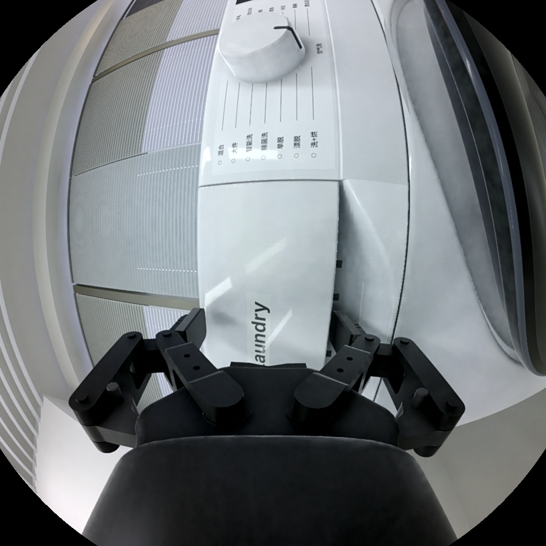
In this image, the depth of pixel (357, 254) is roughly 0.14 m.
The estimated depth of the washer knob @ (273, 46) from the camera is 0.08 m.
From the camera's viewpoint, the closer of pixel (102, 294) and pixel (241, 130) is pixel (241, 130).
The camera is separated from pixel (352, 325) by 0.12 m.
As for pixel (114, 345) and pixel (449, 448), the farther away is pixel (449, 448).
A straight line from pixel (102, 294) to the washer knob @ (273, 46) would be 1.97 m long.
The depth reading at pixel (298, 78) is 0.10 m.
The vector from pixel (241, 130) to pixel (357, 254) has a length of 0.11 m.
